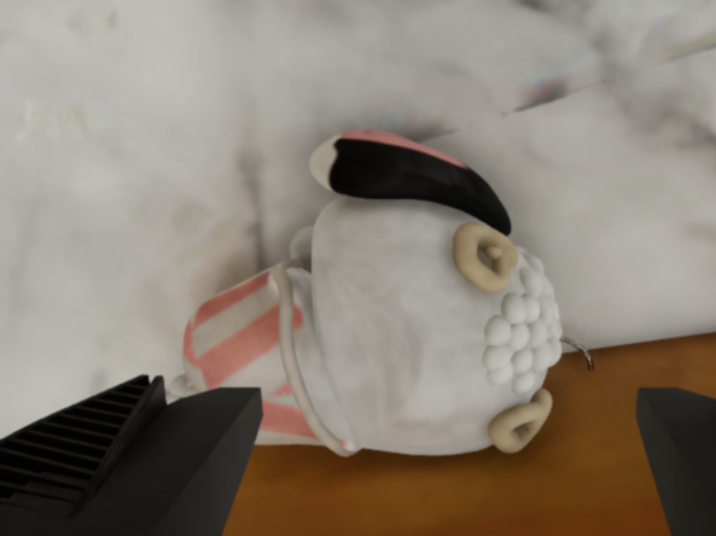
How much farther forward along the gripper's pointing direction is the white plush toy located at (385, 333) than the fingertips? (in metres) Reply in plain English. The axial distance from the jaws to the white plush toy located at (385, 333) is 0.024 m.
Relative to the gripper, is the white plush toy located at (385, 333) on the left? yes
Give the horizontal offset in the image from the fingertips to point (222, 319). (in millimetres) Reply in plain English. Compared with the fingertips, point (222, 319) sits off to the side by 68 mm to the left.
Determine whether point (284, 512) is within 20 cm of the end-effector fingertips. yes
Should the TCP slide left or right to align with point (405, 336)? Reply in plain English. Compared with the jaws, point (405, 336) is off to the left.
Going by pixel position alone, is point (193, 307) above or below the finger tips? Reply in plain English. In the picture, point (193, 307) is above the finger tips.
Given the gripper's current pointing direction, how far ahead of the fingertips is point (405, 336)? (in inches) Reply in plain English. To be level with point (405, 336), the gripper must still advance 0.8 in.
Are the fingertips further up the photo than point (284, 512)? Yes.
